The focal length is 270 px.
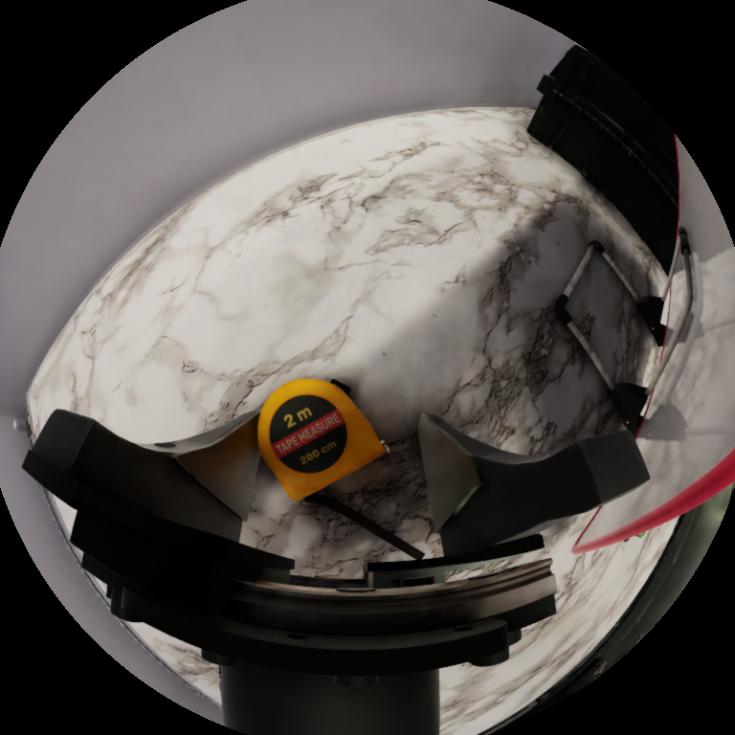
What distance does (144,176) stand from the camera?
5.10 inches

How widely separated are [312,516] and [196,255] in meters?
0.210

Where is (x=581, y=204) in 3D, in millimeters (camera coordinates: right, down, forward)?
(292, -223, 230)

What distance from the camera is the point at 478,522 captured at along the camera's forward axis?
75 mm

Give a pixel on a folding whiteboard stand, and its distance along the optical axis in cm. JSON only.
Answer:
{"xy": [651, 312], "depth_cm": 18.3}

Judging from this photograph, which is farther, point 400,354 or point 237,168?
point 237,168

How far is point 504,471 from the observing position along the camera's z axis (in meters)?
0.064

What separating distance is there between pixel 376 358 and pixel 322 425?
55mm

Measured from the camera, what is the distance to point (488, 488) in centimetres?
7.2

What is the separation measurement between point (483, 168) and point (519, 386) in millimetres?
240

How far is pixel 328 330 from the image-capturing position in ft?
0.539

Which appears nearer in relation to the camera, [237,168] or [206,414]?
[206,414]

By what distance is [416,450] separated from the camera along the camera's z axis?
15.2 centimetres

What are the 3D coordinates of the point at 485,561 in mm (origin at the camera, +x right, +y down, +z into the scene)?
(36, 59, 60)

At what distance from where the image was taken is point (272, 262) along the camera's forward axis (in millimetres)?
172

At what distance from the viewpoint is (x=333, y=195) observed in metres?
0.190

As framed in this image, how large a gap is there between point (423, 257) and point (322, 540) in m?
0.202
